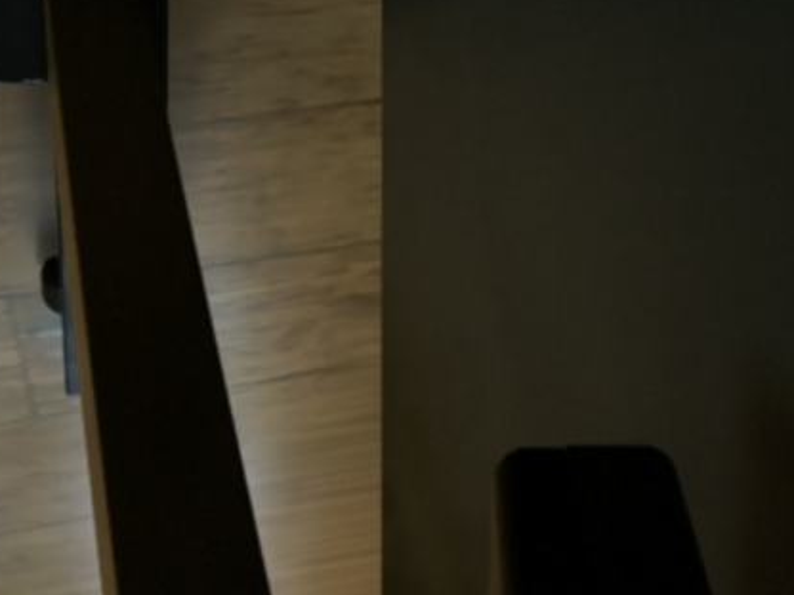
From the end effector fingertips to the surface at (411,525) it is 15.7cm.
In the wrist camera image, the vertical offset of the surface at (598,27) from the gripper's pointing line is 2.5cm up.
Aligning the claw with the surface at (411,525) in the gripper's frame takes 1.3cm left and 8.9cm down.
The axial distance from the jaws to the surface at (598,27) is 3.7cm.
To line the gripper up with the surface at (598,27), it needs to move 0.4cm right.
